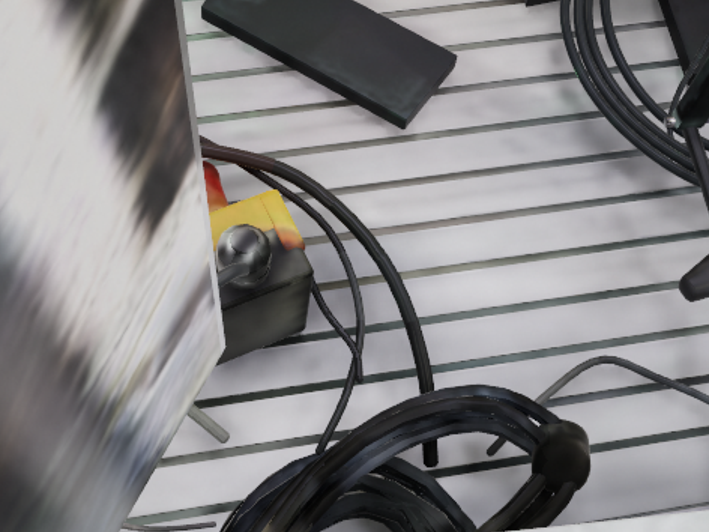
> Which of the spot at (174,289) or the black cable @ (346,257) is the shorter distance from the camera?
the spot at (174,289)
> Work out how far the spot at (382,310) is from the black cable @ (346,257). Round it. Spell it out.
five centimetres
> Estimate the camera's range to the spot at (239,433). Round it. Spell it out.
eighty-three centimetres
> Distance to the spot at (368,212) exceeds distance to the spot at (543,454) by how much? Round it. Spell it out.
twelve centimetres
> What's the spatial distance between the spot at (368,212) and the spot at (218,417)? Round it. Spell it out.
sixteen centimetres
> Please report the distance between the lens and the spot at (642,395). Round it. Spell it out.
eighty-six centimetres
